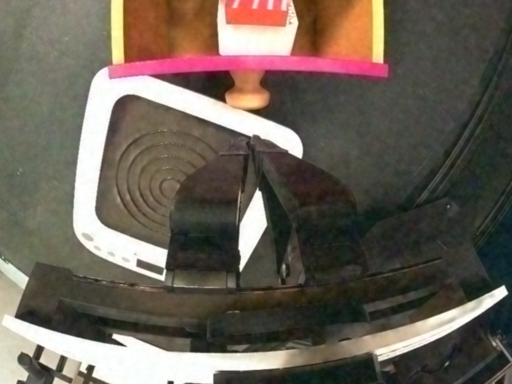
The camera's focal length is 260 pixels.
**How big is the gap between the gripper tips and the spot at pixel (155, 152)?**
Estimated at 66 millimetres.

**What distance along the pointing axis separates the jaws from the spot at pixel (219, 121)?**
Around 21 millimetres to go.

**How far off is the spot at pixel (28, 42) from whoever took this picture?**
Approximately 167 millimetres.

